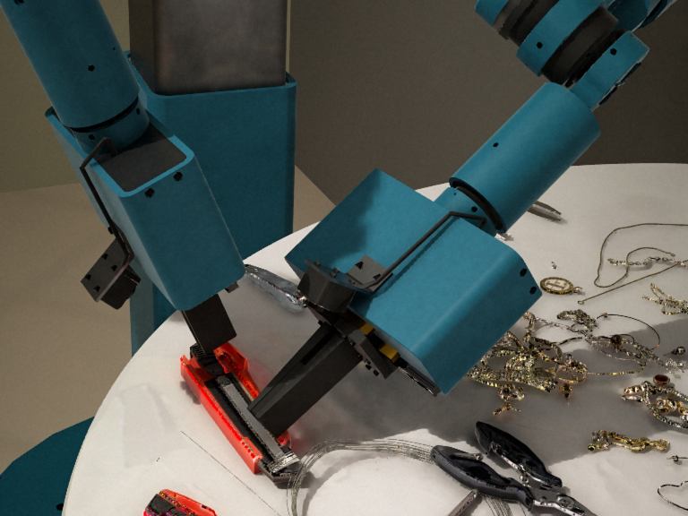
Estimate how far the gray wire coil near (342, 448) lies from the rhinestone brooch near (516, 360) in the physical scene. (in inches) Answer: 6.6 in.
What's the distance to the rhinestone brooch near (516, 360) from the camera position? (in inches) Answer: 33.0 in.
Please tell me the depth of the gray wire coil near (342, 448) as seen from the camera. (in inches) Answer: 28.7 in.
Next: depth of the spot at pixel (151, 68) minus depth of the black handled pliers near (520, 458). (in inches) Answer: 14.8 in.
